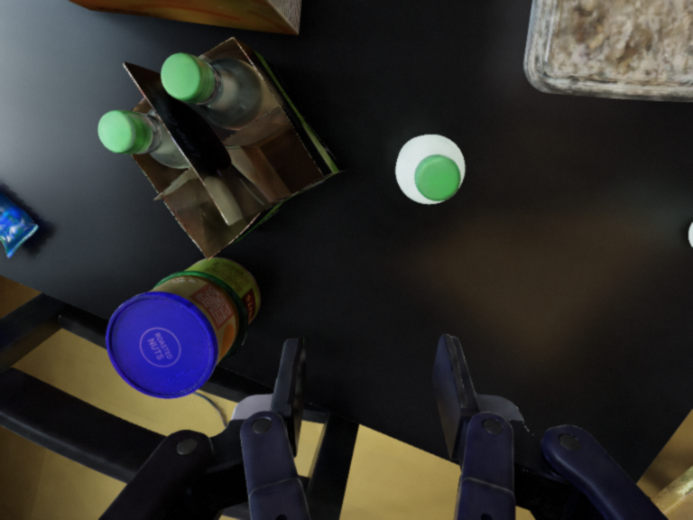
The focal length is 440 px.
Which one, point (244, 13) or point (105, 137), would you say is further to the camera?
point (244, 13)

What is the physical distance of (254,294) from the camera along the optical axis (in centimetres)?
44.6

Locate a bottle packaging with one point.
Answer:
[252,172]

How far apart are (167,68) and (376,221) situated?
0.231m

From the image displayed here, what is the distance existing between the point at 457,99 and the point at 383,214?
0.120 meters

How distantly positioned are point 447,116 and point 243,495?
13.93 inches

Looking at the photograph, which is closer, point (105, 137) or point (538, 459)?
point (538, 459)

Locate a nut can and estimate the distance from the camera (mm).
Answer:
(174, 327), 339 mm

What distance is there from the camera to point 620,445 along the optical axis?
0.460m

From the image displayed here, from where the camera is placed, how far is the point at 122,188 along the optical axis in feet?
1.465

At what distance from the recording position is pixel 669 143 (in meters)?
0.379

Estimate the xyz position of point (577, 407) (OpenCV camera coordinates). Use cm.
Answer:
(23.7, 15.1, 45.4)

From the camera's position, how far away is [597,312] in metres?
0.425

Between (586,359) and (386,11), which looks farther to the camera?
(586,359)

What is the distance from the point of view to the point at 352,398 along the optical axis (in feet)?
1.578

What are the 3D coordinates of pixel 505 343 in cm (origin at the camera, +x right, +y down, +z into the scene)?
(16.0, 8.4, 44.4)

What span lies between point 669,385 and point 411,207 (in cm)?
31.1

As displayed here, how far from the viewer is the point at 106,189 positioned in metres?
0.449

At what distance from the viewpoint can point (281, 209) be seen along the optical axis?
1.423 ft
